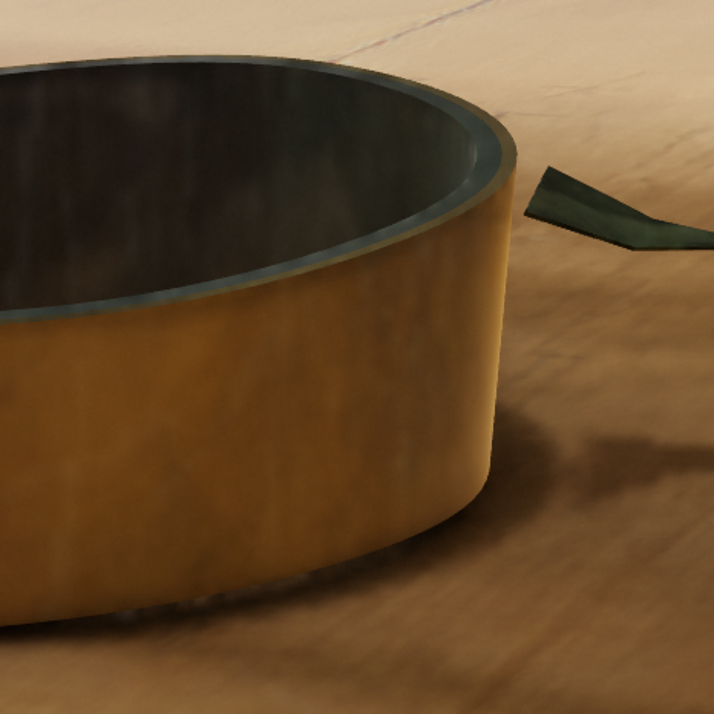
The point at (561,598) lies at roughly 22.1 cm from the camera.
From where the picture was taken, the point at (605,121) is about 38.0 cm away.
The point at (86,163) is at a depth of 28.7 cm.
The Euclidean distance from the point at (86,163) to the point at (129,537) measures 7.7 cm.
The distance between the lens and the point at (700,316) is 29.2 cm.
